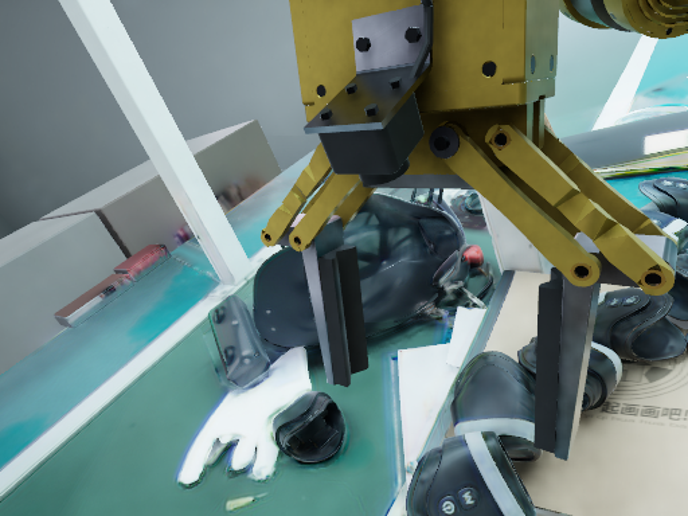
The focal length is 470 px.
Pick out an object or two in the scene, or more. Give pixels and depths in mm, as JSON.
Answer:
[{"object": "black rounded shell", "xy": [294, 426], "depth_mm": 350}, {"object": "white glove", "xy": [266, 394], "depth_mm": 436}]

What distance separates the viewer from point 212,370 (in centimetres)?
53.2

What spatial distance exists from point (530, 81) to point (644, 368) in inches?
9.70

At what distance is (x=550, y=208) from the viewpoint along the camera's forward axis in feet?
0.55

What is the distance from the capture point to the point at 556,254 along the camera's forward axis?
0.476 ft

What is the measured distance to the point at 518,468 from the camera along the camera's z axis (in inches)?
10.54

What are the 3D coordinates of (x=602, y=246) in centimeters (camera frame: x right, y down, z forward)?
(7.7, -0.3, 13.8)

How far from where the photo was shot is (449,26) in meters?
0.14

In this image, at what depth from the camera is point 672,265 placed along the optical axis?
13.3 cm

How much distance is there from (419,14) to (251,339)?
37.8 cm

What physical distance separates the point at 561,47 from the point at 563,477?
128.6 cm

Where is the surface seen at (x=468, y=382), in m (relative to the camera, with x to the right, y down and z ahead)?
(0.076, 0.076, 0.285)

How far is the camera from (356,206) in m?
0.22

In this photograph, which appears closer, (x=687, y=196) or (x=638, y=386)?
(x=638, y=386)

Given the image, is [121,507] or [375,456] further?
[121,507]

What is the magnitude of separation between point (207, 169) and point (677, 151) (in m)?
0.94

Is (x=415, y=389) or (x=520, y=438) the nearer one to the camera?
(x=520, y=438)

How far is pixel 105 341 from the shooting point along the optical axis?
707 mm
